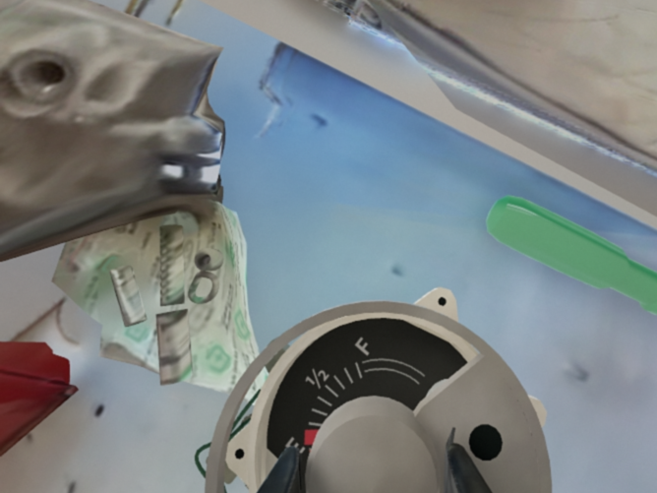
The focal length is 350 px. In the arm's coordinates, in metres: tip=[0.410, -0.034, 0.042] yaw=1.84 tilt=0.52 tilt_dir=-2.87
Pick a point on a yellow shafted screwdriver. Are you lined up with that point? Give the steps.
Yellow shafted screwdriver: at (592, 263)
Spot straight below the gripper: (376, 397)
Error right in the picture ≈ 0.094 m
Error up in the picture ≈ 0.054 m
Picture right, in the arm's axes = (cos(yaw), sin(yaw)) = (cos(1.84), sin(1.84)) = (-0.266, 0.964)
Picture up, in the arm's axes = (-sin(yaw), cos(yaw)) = (-0.964, -0.266)
Move = error right * picture right + error up * picture up = 0.094 * (-0.266, 0.964) + 0.054 * (-0.964, -0.266) = (-0.077, 0.076) m
Goal = tip + move = (0.410, -0.034) + (-0.077, 0.076) = (0.333, 0.042) m
Distance to move = sqrt((-0.077)^2 + 0.076^2) = 0.108 m
Lined up (within 0.02 m)? 0.108 >= 0.02, so no
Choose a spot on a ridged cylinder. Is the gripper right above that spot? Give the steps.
Ridged cylinder: at (167, 291)
Spot straight below the gripper: (376, 397)
Error right in the picture ≈ -0.098 m
Error up in the picture ≈ 0.039 m
Picture right, in the arm's axes = (cos(yaw), sin(yaw)) = (cos(1.84), sin(1.84)) = (-0.266, 0.964)
Picture up, in the arm's axes = (-sin(yaw), cos(yaw)) = (-0.964, -0.266)
Move = error right * picture right + error up * picture up = -0.098 * (-0.266, 0.964) + 0.039 * (-0.964, -0.266) = (-0.012, -0.105) m
Goal = tip + move = (0.410, -0.034) + (-0.012, -0.105) = (0.398, -0.139) m
Distance to move = sqrt((-0.012)^2 + (-0.105)^2) = 0.106 m
Lined up (within 0.02 m)? 0.106 >= 0.02, so no
